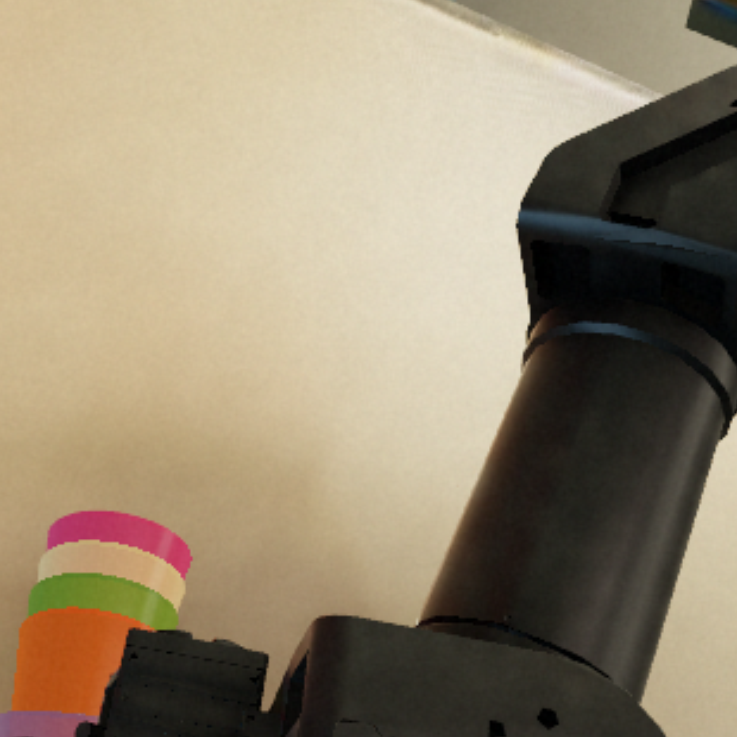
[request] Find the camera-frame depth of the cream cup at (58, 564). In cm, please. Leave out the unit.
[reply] 59.5
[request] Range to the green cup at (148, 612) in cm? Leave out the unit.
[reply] 58.7
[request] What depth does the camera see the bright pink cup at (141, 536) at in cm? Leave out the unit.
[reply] 60.3
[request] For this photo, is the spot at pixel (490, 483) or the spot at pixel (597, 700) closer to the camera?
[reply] spot at pixel (597, 700)
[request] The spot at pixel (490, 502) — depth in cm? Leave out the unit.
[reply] 39.0
